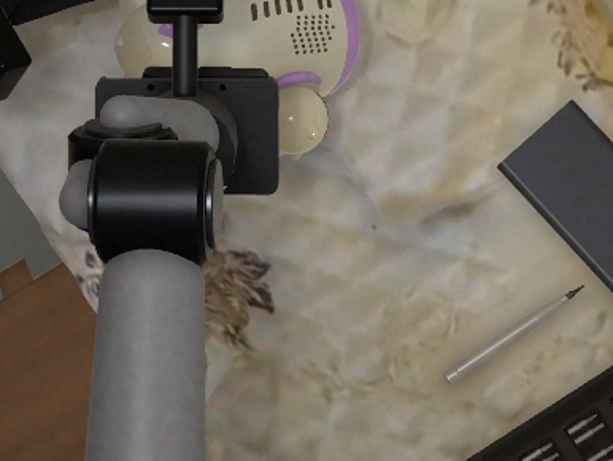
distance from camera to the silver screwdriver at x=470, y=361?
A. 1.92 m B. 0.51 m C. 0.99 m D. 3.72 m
A
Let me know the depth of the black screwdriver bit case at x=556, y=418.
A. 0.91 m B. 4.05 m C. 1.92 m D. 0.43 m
C
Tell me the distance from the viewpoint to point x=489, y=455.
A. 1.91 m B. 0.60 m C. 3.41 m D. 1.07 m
A
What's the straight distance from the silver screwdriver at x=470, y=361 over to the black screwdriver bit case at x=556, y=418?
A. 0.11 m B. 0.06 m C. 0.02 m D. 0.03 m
B
